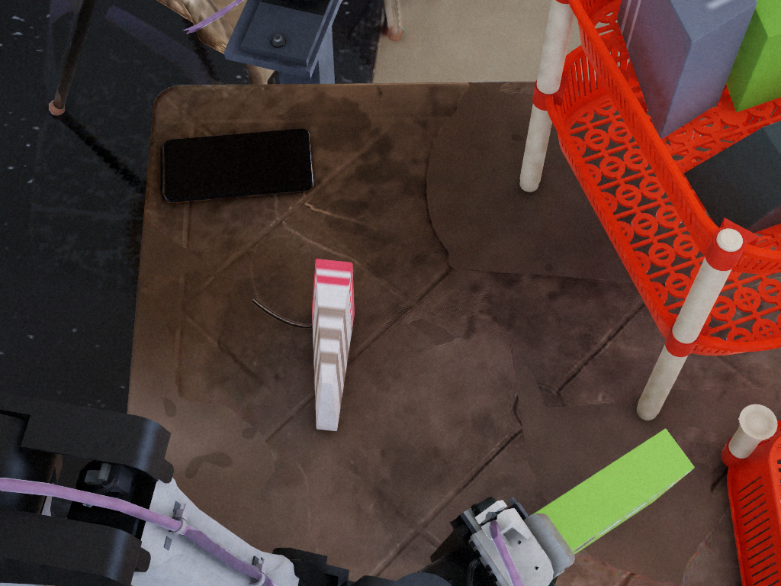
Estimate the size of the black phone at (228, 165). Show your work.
Real size ~ 14.9 cm
Edges: (164, 171), (311, 159)
Size in pixels = sqrt((311 - 164)**2 + (171 - 159)**2) = 147 px
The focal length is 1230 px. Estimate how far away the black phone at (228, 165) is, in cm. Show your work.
Distance from the camera = focal length * real size / size in pixels = 1230 * 14.9 / 147 = 124.7 cm
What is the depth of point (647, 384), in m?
1.075
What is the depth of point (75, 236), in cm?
197.0
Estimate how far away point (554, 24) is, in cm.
102.1
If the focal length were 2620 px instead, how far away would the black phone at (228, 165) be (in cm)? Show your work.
Distance from the camera = focal length * real size / size in pixels = 2620 * 14.9 / 147 = 265.6 cm
